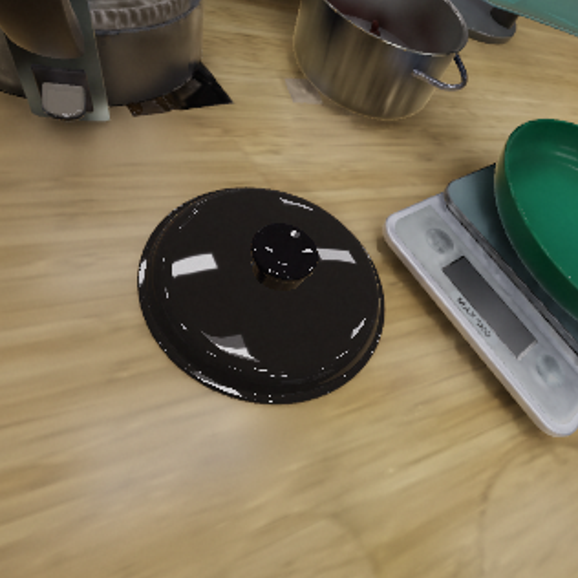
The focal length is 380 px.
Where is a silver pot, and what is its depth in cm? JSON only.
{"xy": [417, 59], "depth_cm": 23.8}
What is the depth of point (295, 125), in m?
0.25
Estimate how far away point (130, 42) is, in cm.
18.8
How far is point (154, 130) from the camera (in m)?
0.21
